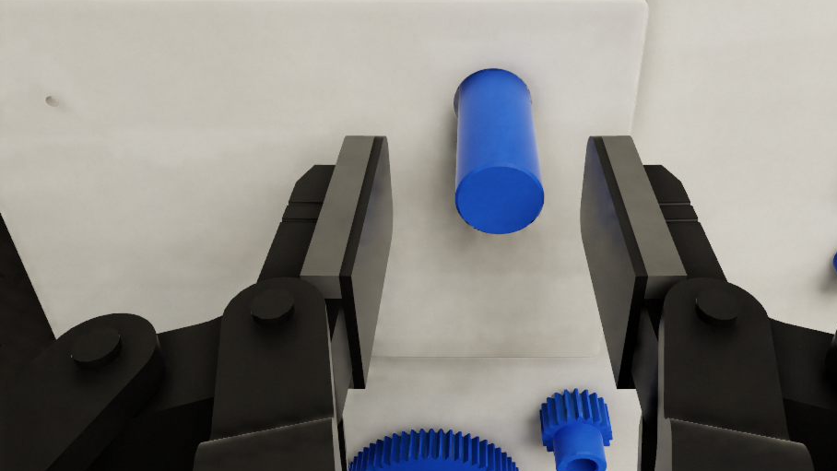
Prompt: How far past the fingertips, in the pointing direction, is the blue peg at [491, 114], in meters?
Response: 0.018 m.

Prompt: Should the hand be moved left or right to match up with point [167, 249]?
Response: Left.

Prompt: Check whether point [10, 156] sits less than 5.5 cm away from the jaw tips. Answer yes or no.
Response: No.

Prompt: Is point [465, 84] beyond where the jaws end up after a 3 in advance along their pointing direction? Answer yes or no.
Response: No.

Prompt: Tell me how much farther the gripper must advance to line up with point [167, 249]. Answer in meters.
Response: 0.036 m.

